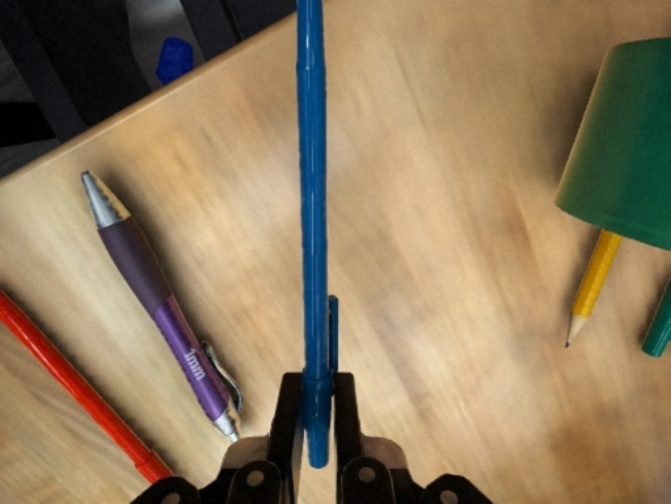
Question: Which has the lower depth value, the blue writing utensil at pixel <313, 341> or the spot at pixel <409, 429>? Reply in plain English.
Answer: The blue writing utensil at pixel <313, 341> and the spot at pixel <409, 429> differ in depth, and the closer of them is the blue writing utensil at pixel <313, 341>.

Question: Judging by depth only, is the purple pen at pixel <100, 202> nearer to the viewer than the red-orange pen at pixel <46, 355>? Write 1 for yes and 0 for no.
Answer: 1

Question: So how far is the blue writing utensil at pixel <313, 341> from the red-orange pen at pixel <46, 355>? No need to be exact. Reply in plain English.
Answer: The vector from the blue writing utensil at pixel <313, 341> to the red-orange pen at pixel <46, 355> has a length of 13 cm.

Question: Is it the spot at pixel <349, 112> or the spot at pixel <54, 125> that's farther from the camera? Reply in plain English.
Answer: Of the spot at pixel <349, 112> and the spot at pixel <54, 125>, the one with the larger depth is the spot at pixel <54, 125>.

